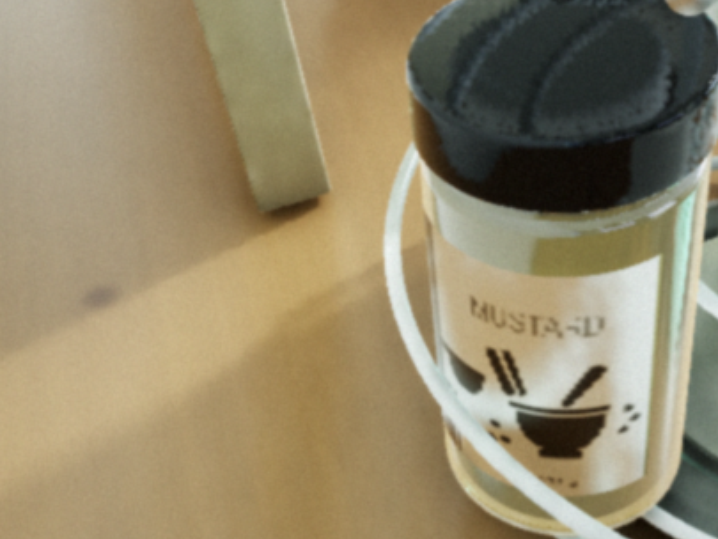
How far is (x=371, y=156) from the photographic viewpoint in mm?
332

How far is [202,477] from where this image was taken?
25.6 cm

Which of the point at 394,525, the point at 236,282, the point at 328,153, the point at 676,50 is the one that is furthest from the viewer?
the point at 328,153

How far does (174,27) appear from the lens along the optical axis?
39.5 cm

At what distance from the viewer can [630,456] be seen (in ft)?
0.675

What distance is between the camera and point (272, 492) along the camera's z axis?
0.251 meters

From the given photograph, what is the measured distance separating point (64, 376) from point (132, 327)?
0.021 m

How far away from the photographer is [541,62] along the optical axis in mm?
173

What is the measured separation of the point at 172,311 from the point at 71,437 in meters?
0.042

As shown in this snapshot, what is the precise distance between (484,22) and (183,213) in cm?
15.6

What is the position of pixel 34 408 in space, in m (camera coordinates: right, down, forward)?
(-0.074, 0.032, 0.275)

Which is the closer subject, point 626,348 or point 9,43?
point 626,348

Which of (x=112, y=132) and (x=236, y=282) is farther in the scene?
(x=112, y=132)

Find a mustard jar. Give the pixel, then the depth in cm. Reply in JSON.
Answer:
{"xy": [502, 112], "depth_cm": 16.5}

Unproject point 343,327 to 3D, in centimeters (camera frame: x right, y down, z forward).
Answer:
(-0.4, 1.3, 28.5)

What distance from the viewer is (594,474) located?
0.676 ft

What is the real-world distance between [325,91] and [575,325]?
190mm

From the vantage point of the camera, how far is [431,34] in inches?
7.16
